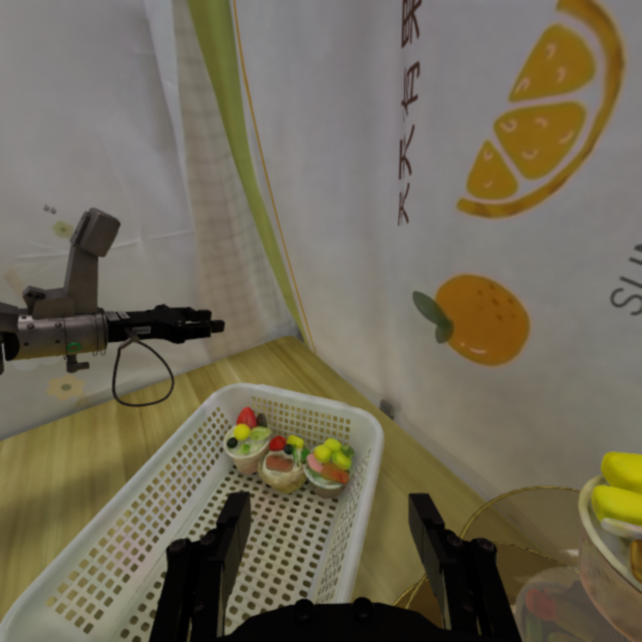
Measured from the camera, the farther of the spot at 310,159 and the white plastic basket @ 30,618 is the spot at 310,159.
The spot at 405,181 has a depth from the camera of 32 cm.
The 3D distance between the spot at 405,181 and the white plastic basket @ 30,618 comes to 52 cm.
